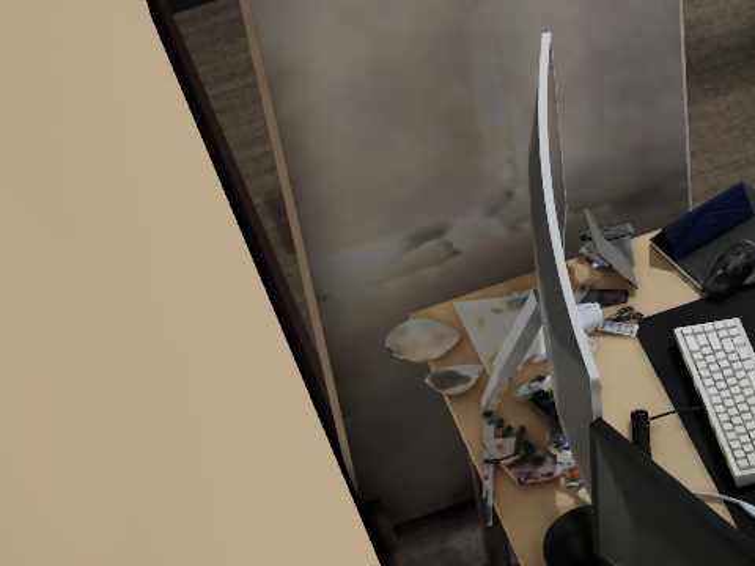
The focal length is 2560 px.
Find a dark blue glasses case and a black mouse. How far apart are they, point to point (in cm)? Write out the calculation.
Dark blue glasses case: at (703, 228), depth ≈ 438.7 cm
Black mouse: at (743, 264), depth ≈ 431.6 cm
Difference across the image ≈ 8.7 cm
Depth difference = 438.7 - 431.6 = 7.1 cm
Distance = √(difference across the image² + depth difference²) = √(8.7² + 7.1²) = 11.2 cm
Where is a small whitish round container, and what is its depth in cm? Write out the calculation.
Pixel: (458, 381)
Edges: (424, 379), (476, 379)
Span in pixels = 476 - 424 = 52 px
Physical span ≈ 8.6 cm
Distance from the camera = focal length × physical span / span in pixels = 2560 × 8.6 / 52 = 423.4 cm
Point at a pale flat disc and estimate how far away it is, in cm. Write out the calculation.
Pixel: (417, 341)
Edges: (385, 339), (458, 339)
Span in pixels = 458 - 385 = 73 px
Physical span ≈ 12.5 cm
Distance from the camera = focal length × physical span / span in pixels = 2560 × 12.5 / 73 = 438.4 cm
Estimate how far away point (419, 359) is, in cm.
430.2
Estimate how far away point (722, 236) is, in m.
4.41
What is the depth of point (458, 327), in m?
4.35
